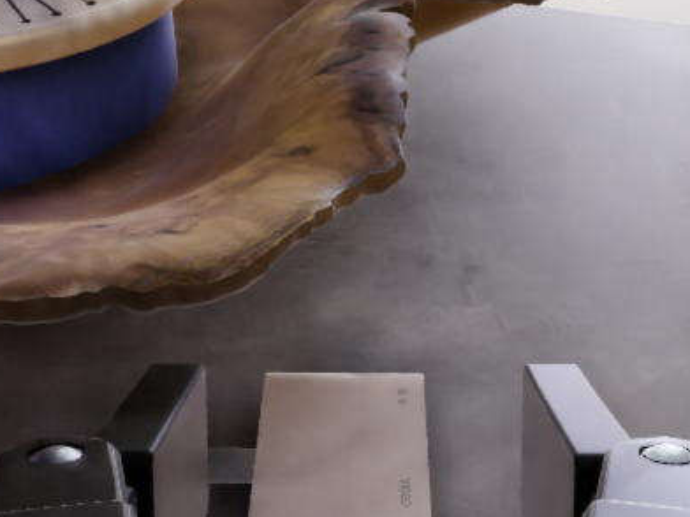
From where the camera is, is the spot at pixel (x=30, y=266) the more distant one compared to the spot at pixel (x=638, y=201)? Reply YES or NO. NO
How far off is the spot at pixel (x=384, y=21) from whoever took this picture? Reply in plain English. About 183 mm.
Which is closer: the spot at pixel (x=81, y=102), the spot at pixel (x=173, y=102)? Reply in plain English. The closer one is the spot at pixel (x=81, y=102).
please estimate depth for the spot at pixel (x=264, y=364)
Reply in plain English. I'd estimate 187 mm.
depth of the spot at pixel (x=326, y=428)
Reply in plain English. It's about 162 mm away.
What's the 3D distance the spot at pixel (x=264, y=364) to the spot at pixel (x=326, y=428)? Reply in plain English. The distance is about 28 mm.
